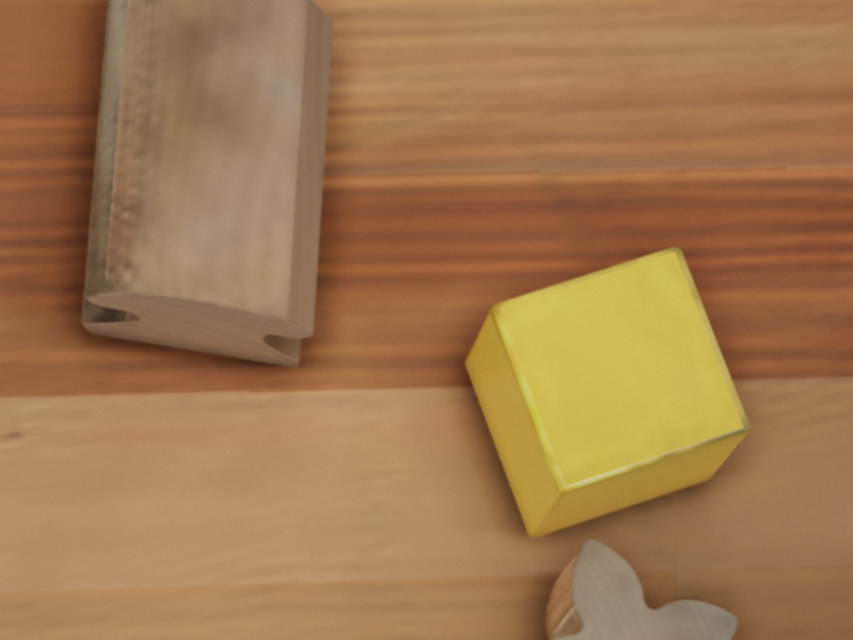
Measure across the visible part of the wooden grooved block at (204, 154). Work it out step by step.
Actual size ≈ 3.2 cm
Edge pixels: (96, 145), (324, 164)
Size in the image = √((324 - 96)² + (164 - 145)²) = 229 px
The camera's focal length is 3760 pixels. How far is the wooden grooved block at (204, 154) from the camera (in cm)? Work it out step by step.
Distance from the camera = focal length × actual size / size in the image = 3760 × 3.2 / 229 = 52.5 cm
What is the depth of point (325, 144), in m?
0.558
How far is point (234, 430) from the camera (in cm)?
54.4
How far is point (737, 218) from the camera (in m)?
0.561
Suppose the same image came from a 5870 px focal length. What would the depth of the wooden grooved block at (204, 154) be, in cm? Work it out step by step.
Distance from the camera = focal length × actual size / size in the image = 5870 × 3.2 / 229 = 82.0 cm
